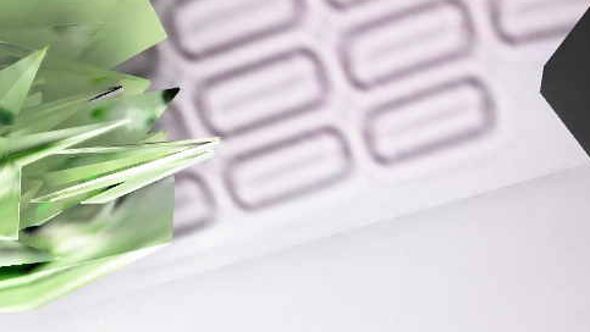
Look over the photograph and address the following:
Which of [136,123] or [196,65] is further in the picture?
[196,65]

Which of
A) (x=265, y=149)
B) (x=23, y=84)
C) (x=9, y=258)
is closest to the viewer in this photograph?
(x=23, y=84)

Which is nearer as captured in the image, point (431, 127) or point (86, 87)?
point (86, 87)

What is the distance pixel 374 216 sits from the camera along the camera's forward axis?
18.5cm

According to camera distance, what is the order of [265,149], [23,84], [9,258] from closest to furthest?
[23,84]
[9,258]
[265,149]

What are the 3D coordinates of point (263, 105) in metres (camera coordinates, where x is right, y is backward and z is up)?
(-0.005, -0.174, 0.010)

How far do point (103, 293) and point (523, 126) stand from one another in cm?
7.8

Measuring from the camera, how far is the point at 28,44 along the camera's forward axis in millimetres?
148

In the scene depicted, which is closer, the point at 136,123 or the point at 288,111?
the point at 136,123

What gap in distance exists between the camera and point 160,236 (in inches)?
6.64

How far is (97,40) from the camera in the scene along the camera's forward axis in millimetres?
152

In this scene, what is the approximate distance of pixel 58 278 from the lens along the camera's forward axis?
0.529 feet

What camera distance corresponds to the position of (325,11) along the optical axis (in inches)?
6.61

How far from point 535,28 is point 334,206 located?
44mm

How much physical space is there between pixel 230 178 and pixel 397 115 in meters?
0.030

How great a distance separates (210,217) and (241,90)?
0.078 ft

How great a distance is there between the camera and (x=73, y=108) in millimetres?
134

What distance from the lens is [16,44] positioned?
0.485 ft

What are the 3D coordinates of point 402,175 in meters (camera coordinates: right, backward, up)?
(0.018, -0.182, -0.002)

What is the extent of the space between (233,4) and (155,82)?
18 mm

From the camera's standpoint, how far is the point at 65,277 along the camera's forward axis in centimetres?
16.2

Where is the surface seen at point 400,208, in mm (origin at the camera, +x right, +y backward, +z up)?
(18, -185, -7)

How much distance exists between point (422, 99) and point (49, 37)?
0.205 ft
